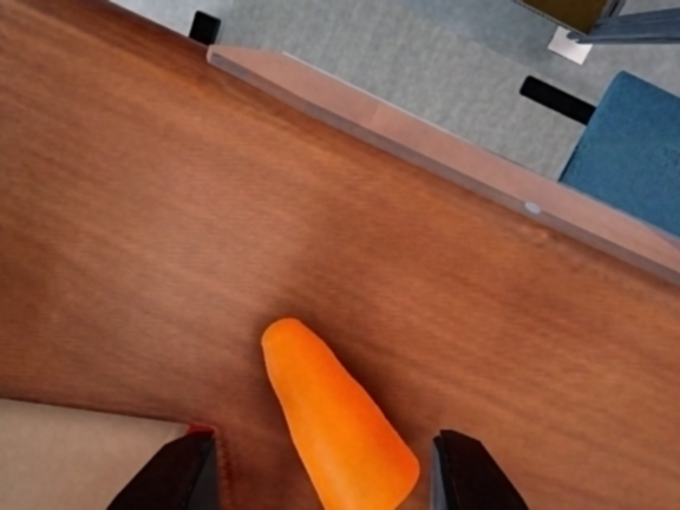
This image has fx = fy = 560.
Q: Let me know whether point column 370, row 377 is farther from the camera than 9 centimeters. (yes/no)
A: yes
